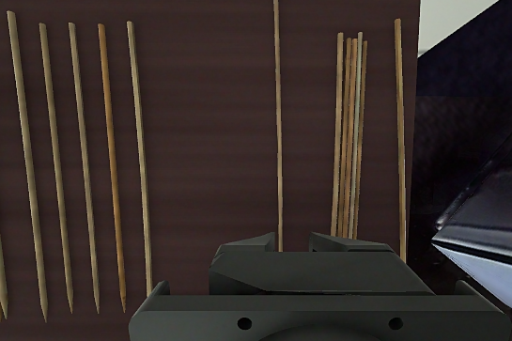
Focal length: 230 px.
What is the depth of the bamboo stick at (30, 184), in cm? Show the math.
Actual size: about 23.2 cm
Endpoints: (11, 11), (46, 320)
Size in pixels = sqrt((46 - 11)^2 + (320 - 11)^2) = 311 px
Distance from the camera = focal length * actual size / size in pixels = 230 * 23.2 / 311 = 17.2 cm
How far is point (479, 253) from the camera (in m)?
0.38
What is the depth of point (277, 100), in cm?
17.2
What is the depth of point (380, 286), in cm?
6.9
